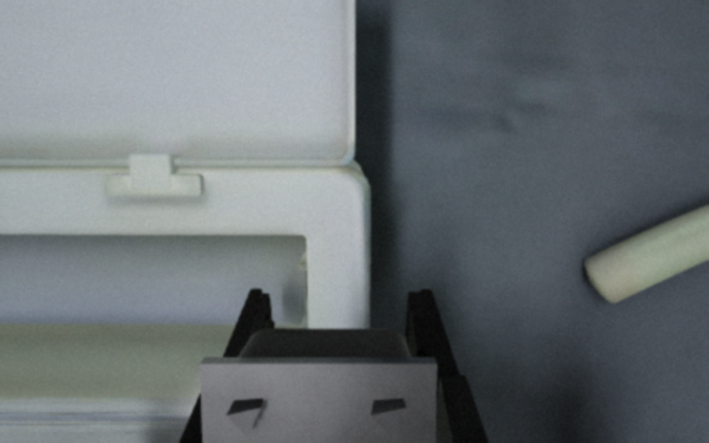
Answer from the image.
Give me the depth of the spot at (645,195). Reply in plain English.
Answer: I'd estimate 0.21 m.
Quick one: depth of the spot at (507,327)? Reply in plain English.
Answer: 0.23 m or so.
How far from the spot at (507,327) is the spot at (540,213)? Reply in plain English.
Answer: approx 0.06 m
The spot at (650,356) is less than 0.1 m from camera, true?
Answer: no
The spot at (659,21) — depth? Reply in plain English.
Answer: Close to 0.20 m.
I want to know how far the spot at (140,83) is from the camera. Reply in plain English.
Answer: About 0.14 m from the camera.
